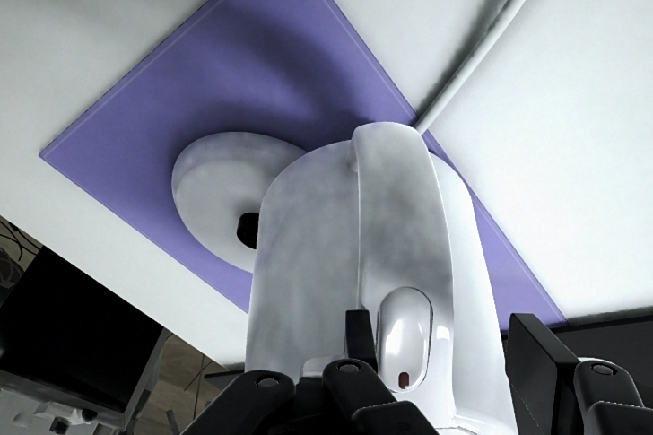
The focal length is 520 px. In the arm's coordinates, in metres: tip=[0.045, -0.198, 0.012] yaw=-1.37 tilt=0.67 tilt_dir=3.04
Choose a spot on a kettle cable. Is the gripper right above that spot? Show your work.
Kettle cable: at (504, 13)
Going straight down, the gripper lands at: (441, 299)
Error right in the image ≈ 0.007 m
Error up in the image ≈ 0.037 m
Image right, in the arm's axes = (cos(yaw), sin(yaw)) = (cos(-1.37), sin(-1.37)) = (0.199, -0.980)
Image up, in the arm's axes = (-sin(yaw), cos(yaw)) = (0.980, 0.199)
Move = error right · image right + error up · image up = 0.007 · (0.199, -0.980) + 0.037 · (0.980, 0.199) = (0.038, 0.001) m
Goal = tip + move = (0.045, -0.198) + (0.038, 0.001) = (0.083, -0.197) m
Distance to move = √(0.038² + 0.001²) = 0.038 m
Lined up (within 0.02 m)? 0.038 ≥ 0.02, so no
